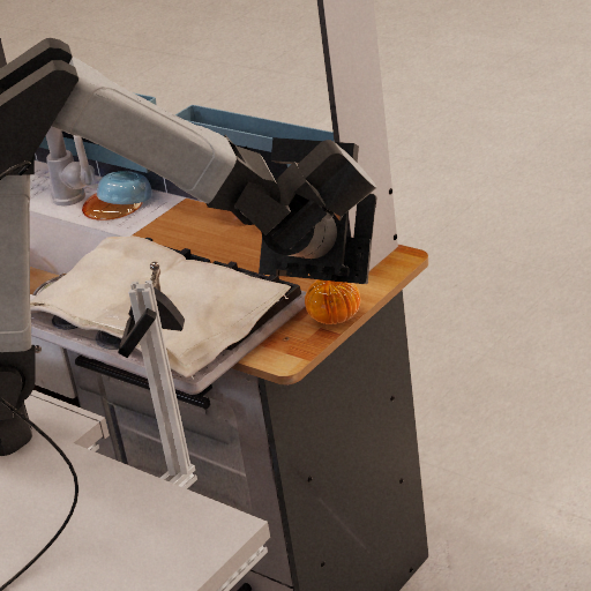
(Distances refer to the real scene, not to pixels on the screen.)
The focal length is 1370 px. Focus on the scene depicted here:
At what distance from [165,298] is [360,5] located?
44.4 centimetres

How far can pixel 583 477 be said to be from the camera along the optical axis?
2133 mm

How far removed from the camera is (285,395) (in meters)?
1.619

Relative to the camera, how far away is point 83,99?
4.166 ft

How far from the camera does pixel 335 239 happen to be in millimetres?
1493

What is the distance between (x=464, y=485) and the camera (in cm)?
215.2

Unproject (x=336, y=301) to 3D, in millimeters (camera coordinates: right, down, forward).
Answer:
(47, 7, 1586)

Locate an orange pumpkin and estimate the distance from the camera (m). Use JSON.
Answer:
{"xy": [331, 309], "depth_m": 1.587}

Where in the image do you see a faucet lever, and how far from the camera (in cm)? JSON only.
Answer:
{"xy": [88, 173], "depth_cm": 193.3}

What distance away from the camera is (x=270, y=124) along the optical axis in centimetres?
176.2

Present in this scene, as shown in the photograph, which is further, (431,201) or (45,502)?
(431,201)

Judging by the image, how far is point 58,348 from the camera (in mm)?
1787

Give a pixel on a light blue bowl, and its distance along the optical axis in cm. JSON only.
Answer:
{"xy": [131, 185], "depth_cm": 191.9}

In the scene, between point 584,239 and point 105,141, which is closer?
point 105,141

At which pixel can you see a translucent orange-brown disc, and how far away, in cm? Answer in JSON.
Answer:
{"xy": [92, 211], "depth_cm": 191.9}

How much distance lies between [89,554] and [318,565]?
1.768ft

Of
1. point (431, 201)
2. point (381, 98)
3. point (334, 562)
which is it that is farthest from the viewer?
point (431, 201)

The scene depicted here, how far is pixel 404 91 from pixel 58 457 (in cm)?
221.7

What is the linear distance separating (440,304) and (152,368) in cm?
132.9

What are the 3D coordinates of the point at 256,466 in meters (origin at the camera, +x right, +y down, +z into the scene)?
(-0.047, 0.208, 1.669)

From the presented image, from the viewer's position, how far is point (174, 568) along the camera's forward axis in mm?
1259
